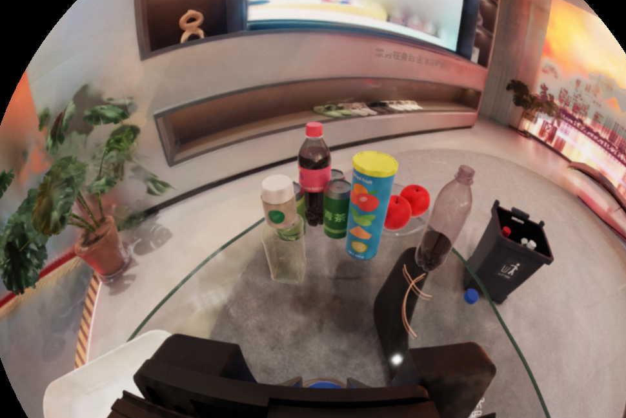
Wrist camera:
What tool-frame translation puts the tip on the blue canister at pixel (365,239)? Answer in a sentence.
Go 67 millimeters to the right, 7 millimeters up and 305 millimeters forward.
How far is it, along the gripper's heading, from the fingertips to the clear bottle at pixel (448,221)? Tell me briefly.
Around 241 millimeters forward.
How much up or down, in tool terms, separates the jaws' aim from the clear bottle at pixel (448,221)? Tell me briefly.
Approximately 55 millimeters up.
